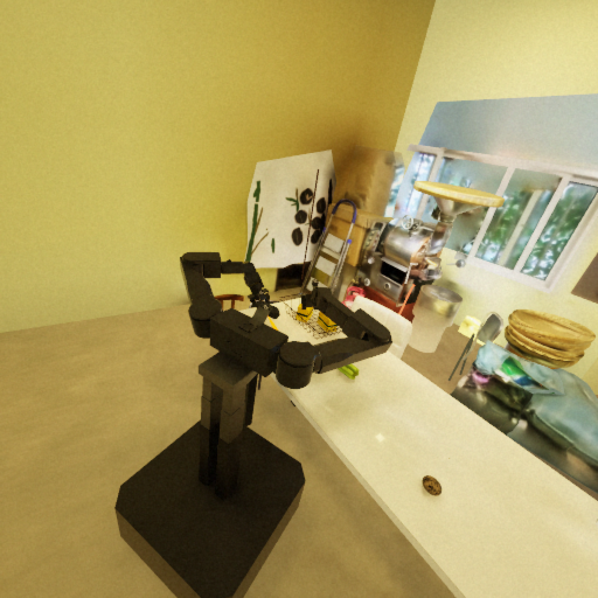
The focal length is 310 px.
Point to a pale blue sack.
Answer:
[492, 362]

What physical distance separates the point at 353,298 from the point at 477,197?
4.477 ft

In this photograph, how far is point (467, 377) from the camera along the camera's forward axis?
2.303 meters

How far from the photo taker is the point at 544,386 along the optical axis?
1986 millimetres

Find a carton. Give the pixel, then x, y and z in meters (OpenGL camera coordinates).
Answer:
(387, 201), at (0.854, 0.945, -3.023)

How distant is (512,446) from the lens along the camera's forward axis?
115.4 centimetres

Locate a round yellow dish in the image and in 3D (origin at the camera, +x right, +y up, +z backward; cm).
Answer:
[460,195], at (110.7, 70.7, -213.5)

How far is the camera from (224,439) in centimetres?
112.6

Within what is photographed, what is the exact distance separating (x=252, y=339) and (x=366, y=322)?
44.3cm

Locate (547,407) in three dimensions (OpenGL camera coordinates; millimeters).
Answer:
(1580, -688, -1986)

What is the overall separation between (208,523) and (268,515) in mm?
231

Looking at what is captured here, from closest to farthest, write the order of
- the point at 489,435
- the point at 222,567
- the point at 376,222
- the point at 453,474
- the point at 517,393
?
1. the point at 453,474
2. the point at 222,567
3. the point at 489,435
4. the point at 517,393
5. the point at 376,222

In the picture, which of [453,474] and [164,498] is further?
[164,498]

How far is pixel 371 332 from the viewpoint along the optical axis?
3.806 ft

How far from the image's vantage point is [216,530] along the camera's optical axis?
1.186 m

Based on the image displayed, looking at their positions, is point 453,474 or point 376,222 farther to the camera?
point 376,222

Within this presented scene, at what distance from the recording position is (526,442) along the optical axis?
77.96 inches

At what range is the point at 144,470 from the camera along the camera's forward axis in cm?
134.0

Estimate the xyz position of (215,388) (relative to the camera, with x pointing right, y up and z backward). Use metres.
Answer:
(-0.292, -0.313, -1.092)

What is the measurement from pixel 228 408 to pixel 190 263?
0.665 meters

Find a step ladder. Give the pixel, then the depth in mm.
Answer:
(331, 242), 3246 mm
